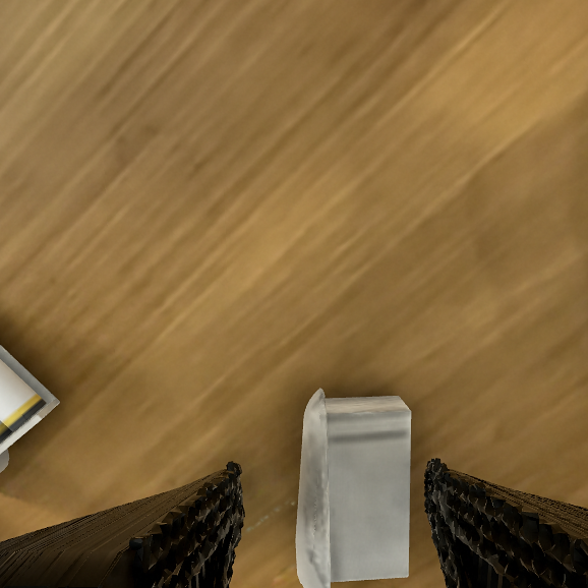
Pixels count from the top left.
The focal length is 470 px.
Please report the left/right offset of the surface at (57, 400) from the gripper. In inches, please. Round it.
left by 3
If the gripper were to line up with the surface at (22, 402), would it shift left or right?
left
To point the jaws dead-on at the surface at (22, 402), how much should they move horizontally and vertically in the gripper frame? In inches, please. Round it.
left by 3, up by 1
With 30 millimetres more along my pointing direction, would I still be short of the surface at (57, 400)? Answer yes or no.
no
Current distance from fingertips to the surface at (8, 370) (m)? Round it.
0.10
